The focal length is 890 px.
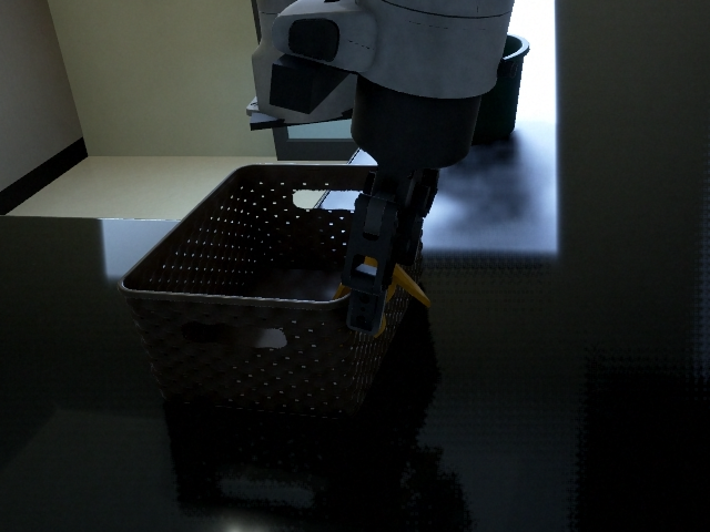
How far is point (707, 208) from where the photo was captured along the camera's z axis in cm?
86.6

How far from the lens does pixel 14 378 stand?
73.6 centimetres

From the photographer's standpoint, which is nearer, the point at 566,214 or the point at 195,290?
the point at 195,290

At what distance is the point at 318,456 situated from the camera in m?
0.607

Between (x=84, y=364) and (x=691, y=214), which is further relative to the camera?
(x=691, y=214)

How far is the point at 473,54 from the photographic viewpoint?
482 millimetres

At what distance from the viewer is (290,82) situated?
0.507 meters

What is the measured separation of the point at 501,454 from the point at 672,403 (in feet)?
0.421

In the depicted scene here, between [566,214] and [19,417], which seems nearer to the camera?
[19,417]

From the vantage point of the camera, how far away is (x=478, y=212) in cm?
91.7

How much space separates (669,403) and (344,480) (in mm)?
231

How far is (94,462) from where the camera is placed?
2.060 feet

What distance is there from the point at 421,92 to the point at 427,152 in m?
0.040

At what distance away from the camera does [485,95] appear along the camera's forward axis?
1046 millimetres

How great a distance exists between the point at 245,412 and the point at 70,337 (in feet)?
0.710

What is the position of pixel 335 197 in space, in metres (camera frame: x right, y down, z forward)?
(-0.022, -0.076, 0.991)

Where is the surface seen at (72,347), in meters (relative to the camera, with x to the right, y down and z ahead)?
(-0.244, 0.071, 0.770)
